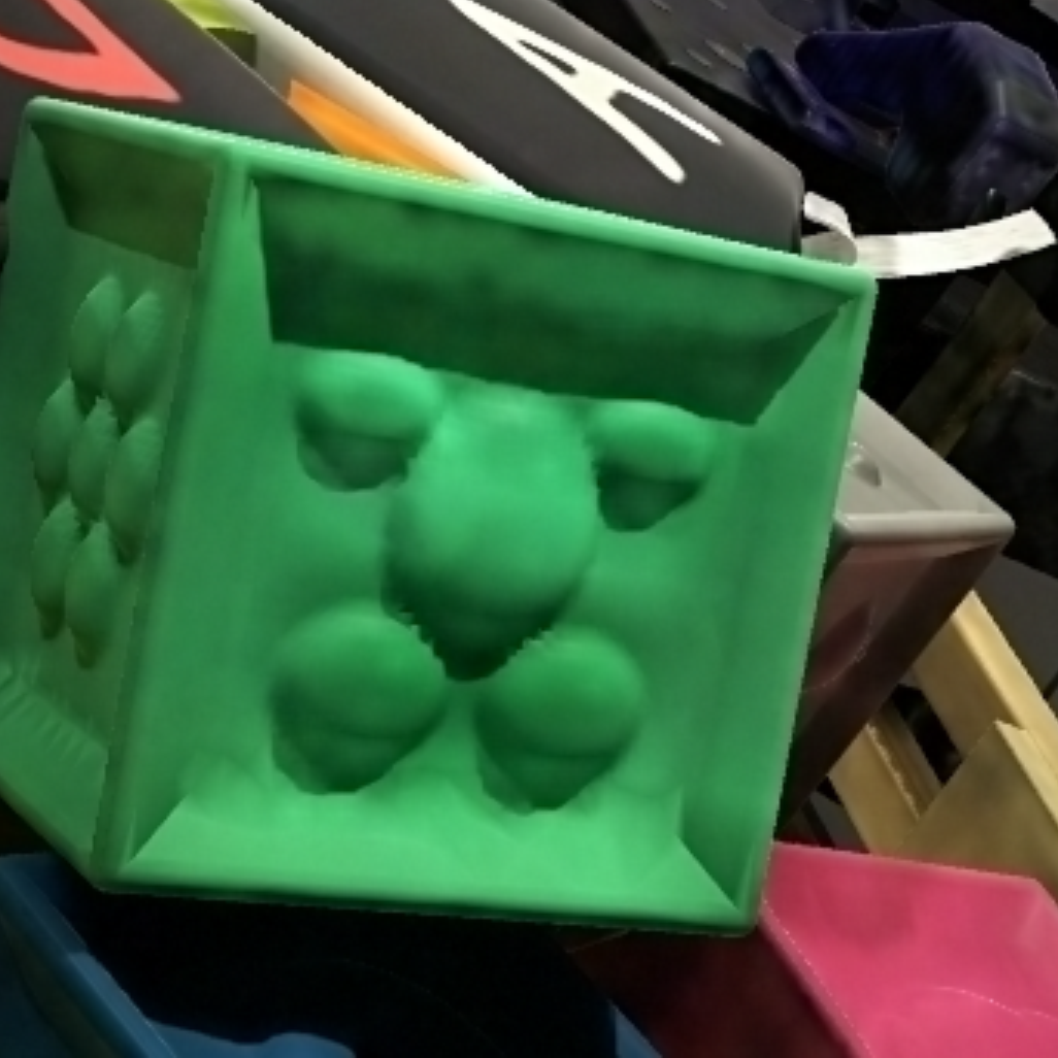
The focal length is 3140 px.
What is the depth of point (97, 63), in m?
0.299
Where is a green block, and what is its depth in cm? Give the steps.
Position in the image: (397, 539)
Edges: (315, 906), (454, 179)
Size in pixels = √((454 − 315)² + (906 − 179)²) = 740 px
Actual size ≈ 5.4 cm
Depth = focal length × actual size ÷ size in pixels = 3140 × 5.4 ÷ 740 = 22.9 cm
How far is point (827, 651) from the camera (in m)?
0.316
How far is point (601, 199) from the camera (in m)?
0.353
